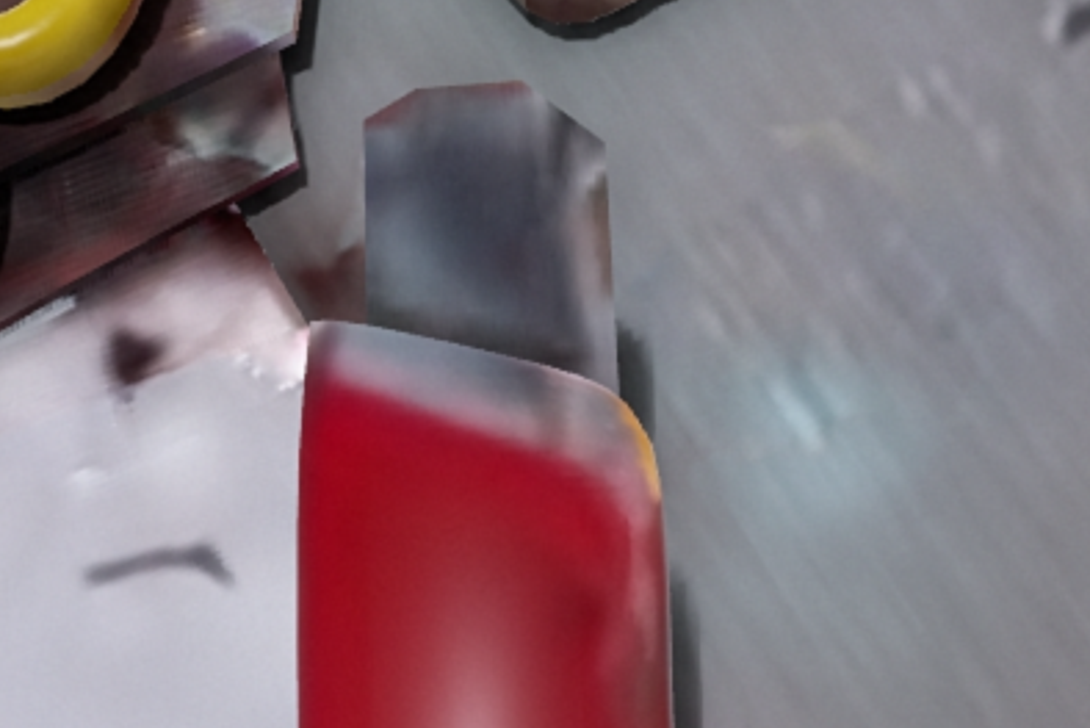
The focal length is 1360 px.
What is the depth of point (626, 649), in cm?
10.5
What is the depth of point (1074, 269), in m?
0.167
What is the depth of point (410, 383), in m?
0.113
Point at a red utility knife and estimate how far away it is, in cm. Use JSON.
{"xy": [543, 532], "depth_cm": 10.8}
